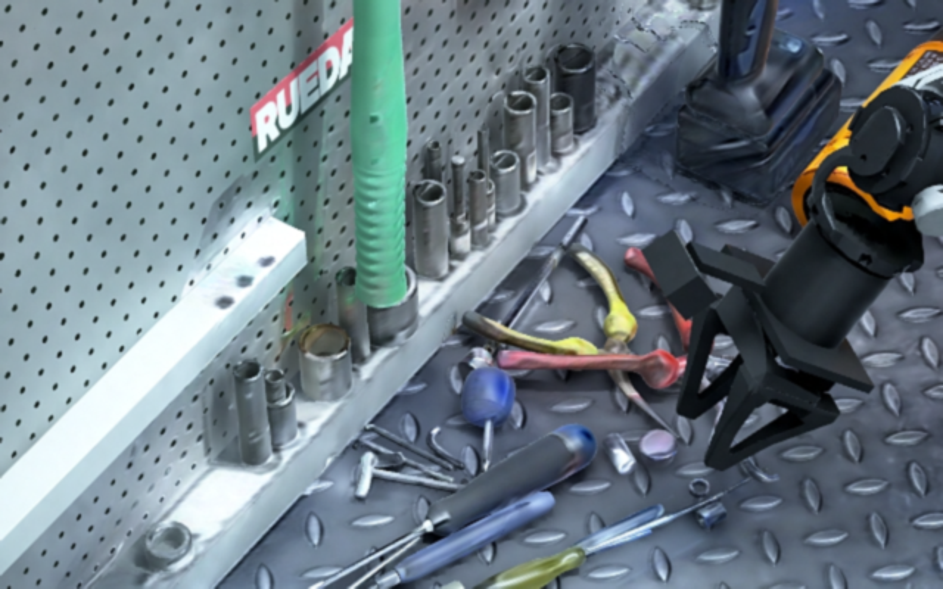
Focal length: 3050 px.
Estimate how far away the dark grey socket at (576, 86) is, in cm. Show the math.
Real span ≈ 2.7 cm
Edges: (554, 85), (594, 87)
Span in pixels = √((594 − 554)² + (87 − 85)²) = 40 px
Distance = focal length × real span / span in pixels = 3050 × 2.7 / 40 = 205.9 cm
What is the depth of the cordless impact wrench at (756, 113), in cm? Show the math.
Real span ≈ 10.9 cm
Edges: (727, 186), (789, 33)
Span in pixels = √((789 − 727)² + (186 − 33)²) = 165 px
Distance = focal length × real span / span in pixels = 3050 × 10.9 / 165 = 201.5 cm
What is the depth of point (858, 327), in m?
1.943
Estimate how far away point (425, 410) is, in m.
1.896
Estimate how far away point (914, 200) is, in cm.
166.1
